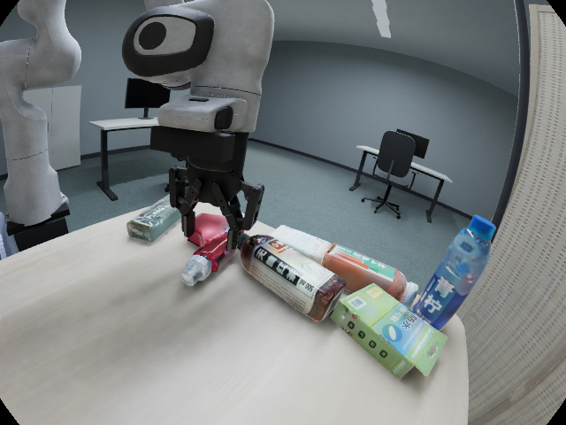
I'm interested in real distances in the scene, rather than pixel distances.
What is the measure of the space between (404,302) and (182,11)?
0.490 m

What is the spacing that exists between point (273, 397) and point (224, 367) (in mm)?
63

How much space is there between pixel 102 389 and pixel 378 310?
1.143 ft

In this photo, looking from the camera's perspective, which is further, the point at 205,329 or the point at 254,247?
the point at 254,247

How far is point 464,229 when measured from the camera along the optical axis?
26.1 cm

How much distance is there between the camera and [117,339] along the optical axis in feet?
0.638

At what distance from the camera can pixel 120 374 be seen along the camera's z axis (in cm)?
15.9

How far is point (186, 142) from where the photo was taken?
0.672ft

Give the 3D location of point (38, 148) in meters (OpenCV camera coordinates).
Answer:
(-0.494, -0.129, 0.270)

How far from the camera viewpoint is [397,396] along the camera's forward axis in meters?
0.193

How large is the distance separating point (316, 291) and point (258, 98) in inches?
9.61

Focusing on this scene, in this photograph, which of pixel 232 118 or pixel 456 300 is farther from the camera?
pixel 456 300

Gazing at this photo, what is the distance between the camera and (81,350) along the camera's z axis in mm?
160

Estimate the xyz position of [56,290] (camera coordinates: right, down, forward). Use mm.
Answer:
(-326, 113, 208)

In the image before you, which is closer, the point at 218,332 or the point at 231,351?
the point at 231,351

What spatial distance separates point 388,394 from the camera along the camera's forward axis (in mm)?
197

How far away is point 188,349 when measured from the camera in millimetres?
218
